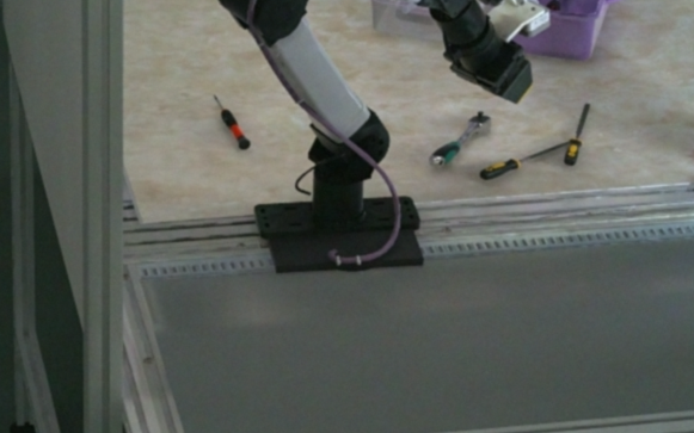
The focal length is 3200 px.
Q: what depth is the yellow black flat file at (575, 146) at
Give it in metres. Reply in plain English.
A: It's about 4.13 m away.
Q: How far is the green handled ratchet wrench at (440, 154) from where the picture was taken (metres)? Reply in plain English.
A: About 4.09 m.
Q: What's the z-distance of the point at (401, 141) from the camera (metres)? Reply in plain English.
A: Close to 4.16 m.
